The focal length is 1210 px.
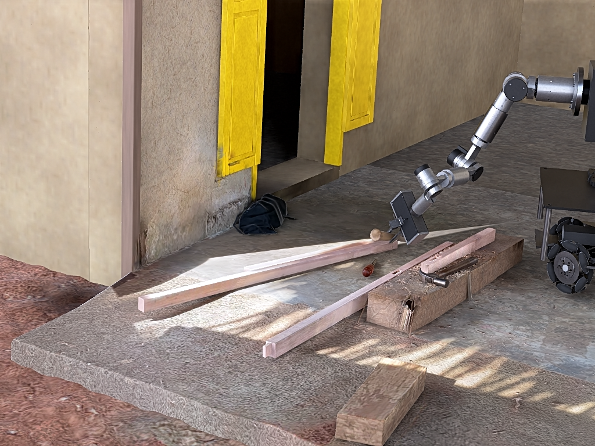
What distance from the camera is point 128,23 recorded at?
380.4 cm

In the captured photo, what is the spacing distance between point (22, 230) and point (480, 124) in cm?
165.8

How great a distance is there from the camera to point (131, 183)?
3.952 metres

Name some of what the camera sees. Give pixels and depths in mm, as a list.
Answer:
- light wooden board (286, 269): 4033 mm
- wooden block (370, 401): 3078 mm
- light wooden beam (473, 243): 4104 mm
- black cloth (265, 220): 4509 mm

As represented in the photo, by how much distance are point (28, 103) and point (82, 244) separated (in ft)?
1.706

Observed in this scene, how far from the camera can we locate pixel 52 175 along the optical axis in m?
4.183

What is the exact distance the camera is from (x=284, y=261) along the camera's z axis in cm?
409.7

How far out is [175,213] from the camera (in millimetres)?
4212

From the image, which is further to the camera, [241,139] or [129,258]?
[241,139]

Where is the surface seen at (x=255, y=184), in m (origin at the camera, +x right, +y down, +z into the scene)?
(-0.162, -0.146, 4.641)

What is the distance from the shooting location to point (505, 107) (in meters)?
3.932

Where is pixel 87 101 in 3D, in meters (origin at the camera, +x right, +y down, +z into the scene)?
(-0.699, -0.403, 4.026)

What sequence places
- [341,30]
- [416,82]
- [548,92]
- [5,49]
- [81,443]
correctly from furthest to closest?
1. [416,82]
2. [341,30]
3. [5,49]
4. [548,92]
5. [81,443]

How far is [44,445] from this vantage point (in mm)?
3090

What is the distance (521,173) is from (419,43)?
31.81 inches

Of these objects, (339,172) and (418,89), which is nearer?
(339,172)

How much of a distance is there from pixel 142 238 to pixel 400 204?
0.872 metres

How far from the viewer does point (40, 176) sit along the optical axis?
165.84 inches
